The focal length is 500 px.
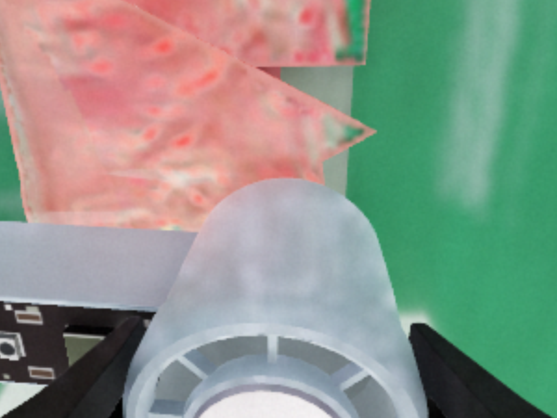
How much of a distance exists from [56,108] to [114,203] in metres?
0.035

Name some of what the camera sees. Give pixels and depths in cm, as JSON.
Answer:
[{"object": "handheld fan", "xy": [255, 305], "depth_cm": 8.5}]

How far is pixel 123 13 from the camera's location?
134 mm

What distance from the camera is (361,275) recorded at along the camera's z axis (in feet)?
0.337

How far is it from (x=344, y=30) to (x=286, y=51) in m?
0.017

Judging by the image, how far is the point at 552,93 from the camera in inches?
6.33

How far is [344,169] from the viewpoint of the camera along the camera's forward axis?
173 millimetres

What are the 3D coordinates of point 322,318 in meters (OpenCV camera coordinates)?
(0.007, 0.017, 0.084)

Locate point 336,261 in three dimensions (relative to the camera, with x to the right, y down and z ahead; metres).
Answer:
(0.011, 0.010, 0.102)

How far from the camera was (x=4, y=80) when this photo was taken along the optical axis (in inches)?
5.62

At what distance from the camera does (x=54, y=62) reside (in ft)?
0.459

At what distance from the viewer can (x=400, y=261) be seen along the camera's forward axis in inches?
7.53

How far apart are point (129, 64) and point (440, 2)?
0.094m

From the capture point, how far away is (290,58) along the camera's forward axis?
14.4cm
